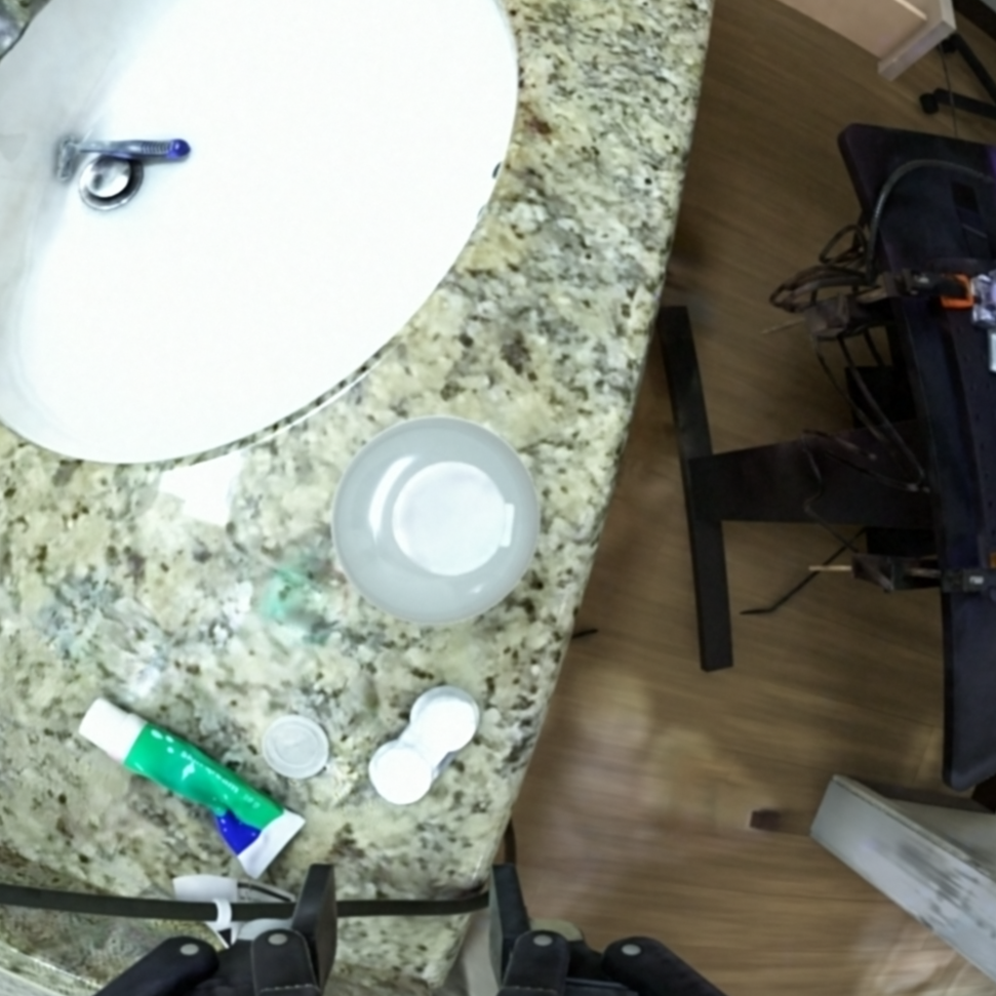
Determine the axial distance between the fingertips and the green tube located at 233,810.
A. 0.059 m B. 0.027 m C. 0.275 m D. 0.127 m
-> D
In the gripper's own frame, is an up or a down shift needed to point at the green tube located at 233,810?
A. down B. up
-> A
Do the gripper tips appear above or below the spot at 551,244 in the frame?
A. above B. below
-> B
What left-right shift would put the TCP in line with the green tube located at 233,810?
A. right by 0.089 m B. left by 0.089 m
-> B
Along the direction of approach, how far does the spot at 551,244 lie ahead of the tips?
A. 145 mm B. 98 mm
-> A
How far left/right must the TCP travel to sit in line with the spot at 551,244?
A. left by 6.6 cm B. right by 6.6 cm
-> B
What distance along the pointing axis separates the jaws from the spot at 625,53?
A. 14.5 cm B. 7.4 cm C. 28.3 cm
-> A
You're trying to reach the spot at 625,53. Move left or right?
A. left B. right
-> B
